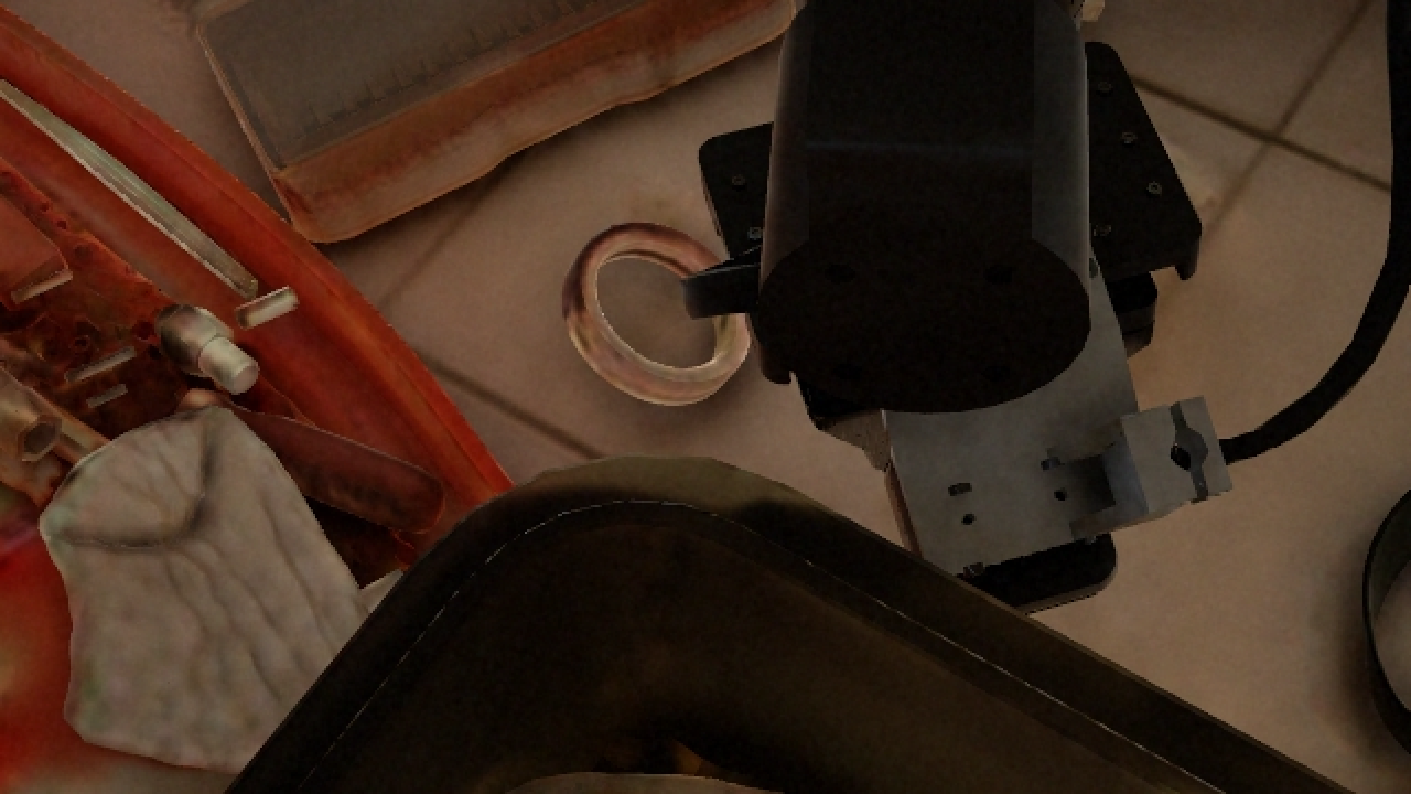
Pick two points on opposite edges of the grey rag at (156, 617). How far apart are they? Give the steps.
Actual span: about 7.4 cm
Edges: (70, 671), (317, 518)
Span in the image = sqrt((317 - 70)^2 + (671 - 518)^2) = 291 px
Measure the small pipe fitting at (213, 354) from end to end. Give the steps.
Actual span: about 3.6 cm
Edges: (159, 313), (253, 384)
Span in the image = sqrt((253 - 159)^2 + (384 - 313)^2) = 118 px
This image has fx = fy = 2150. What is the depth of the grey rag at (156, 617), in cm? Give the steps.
Depth = focal length * actual span / span in the image = 2150 * 7.4 / 291 = 54.7 cm
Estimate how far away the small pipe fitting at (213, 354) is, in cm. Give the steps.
Depth = focal length * actual span / span in the image = 2150 * 3.6 / 118 = 65.6 cm
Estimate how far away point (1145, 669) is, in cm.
57.4
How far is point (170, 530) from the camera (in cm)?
57.6
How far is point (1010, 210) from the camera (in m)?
0.340
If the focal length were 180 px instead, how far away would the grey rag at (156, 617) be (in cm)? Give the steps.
Depth = focal length * actual span / span in the image = 180 * 7.4 / 291 = 4.6 cm
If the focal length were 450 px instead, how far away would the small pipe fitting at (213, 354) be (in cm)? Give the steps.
Depth = focal length * actual span / span in the image = 450 * 3.6 / 118 = 13.7 cm
